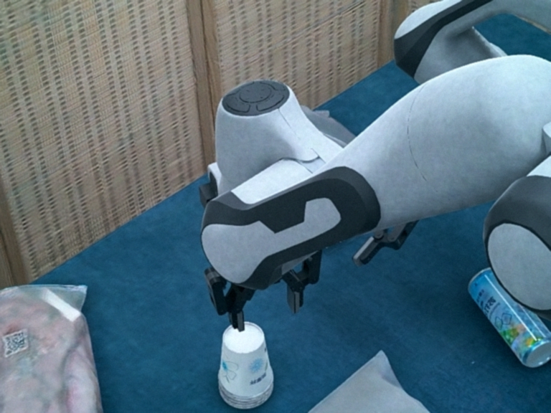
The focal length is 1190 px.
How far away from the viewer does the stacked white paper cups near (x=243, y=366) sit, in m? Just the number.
1.51

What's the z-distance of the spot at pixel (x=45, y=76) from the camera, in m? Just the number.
2.01

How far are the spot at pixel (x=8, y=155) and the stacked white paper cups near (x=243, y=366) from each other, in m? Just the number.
0.73

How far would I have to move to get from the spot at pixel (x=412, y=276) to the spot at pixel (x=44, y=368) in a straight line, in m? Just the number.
0.54

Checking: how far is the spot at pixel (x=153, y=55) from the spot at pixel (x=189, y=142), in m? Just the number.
0.25

